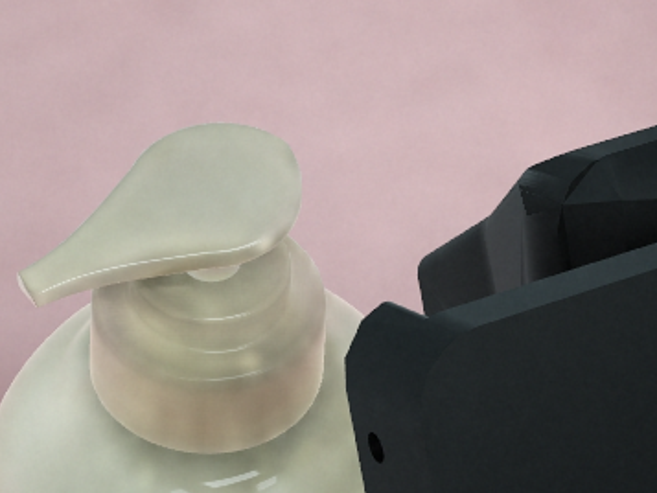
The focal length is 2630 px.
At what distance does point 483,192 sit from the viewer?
590 mm

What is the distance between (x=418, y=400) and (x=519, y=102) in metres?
0.422

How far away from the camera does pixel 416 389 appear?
7.58 inches

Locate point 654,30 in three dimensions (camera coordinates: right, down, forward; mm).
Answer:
(78, -52, 627)

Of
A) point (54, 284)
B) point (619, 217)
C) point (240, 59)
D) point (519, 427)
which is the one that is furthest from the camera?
point (240, 59)

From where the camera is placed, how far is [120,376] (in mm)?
363

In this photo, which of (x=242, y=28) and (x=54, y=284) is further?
(x=242, y=28)

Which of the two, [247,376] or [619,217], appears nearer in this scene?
[619,217]

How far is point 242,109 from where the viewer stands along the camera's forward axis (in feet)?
1.986

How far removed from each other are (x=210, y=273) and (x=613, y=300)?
0.165m

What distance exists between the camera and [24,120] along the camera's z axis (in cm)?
60.0

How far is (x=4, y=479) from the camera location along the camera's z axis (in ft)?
1.257

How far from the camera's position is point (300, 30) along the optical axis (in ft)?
2.047

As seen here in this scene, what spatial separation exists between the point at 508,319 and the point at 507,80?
42.4cm

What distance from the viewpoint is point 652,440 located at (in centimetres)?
20.1

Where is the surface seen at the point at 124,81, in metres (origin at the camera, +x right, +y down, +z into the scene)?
(-0.047, -0.038, 0.610)

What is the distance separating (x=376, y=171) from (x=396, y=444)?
398 millimetres

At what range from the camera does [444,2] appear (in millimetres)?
632

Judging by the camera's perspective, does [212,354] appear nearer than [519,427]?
No

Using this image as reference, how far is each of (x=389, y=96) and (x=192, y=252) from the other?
0.270 m

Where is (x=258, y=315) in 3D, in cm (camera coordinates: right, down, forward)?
(-1.0, 0.9, 35.7)

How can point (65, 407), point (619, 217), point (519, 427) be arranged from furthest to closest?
1. point (65, 407)
2. point (619, 217)
3. point (519, 427)

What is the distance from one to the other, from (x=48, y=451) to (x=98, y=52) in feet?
0.821
